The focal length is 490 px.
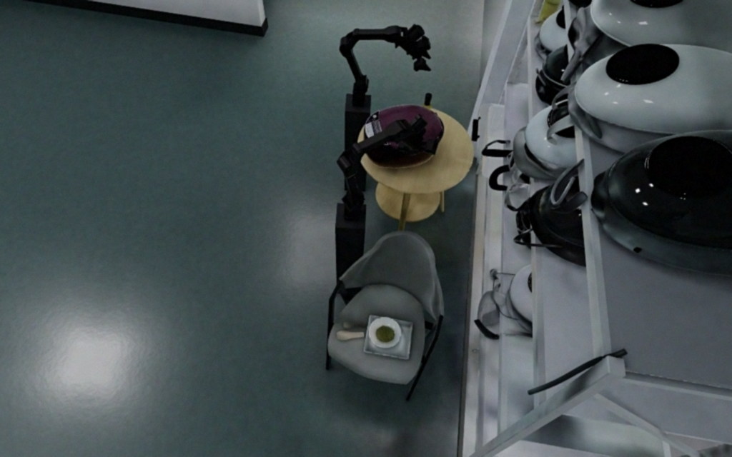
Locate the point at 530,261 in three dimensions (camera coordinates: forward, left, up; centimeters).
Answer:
(221.0, -73.6, -14.9)

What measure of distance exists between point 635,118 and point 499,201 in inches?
60.95

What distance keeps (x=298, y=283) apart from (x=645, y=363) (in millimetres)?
2095

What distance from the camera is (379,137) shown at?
6.415ft

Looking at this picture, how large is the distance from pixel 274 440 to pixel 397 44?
2043mm

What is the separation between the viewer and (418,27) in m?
2.33

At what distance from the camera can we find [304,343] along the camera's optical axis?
8.946ft

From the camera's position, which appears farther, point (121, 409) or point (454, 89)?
point (454, 89)

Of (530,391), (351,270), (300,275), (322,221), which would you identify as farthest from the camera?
(322,221)

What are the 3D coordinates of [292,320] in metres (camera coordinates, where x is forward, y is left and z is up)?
(2.796, 0.416, -0.522)

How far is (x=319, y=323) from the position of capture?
9.164 feet

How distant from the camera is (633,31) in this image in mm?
1471

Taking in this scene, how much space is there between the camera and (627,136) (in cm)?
136.7

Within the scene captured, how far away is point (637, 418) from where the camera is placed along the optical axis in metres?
1.36

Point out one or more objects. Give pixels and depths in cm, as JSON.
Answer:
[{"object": "chair", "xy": [394, 273], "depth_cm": 240.5}, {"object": "grey tray", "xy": [405, 328], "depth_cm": 231.9}, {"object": "white rounded container", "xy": [518, 308], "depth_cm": 196.8}]

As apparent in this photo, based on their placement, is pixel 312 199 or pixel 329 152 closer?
pixel 312 199

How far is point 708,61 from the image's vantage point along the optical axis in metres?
1.32

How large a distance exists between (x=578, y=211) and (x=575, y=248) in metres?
0.13
